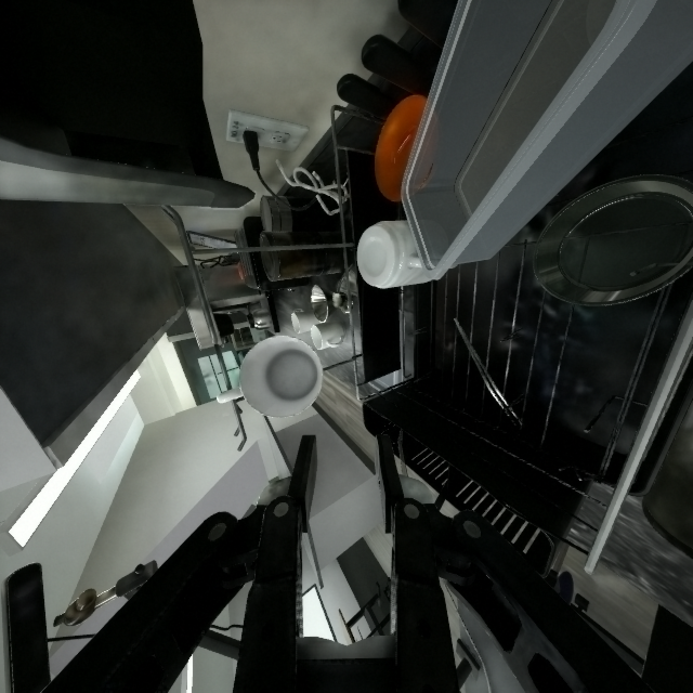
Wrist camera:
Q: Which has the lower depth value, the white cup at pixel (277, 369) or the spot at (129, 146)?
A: spot at (129, 146)
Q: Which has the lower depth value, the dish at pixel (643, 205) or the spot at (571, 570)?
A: dish at pixel (643, 205)
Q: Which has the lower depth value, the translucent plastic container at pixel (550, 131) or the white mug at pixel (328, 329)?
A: translucent plastic container
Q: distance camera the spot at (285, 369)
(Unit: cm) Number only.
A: 26.7
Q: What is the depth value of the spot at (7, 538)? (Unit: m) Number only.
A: 1.034
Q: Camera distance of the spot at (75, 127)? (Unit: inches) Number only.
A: 2.7
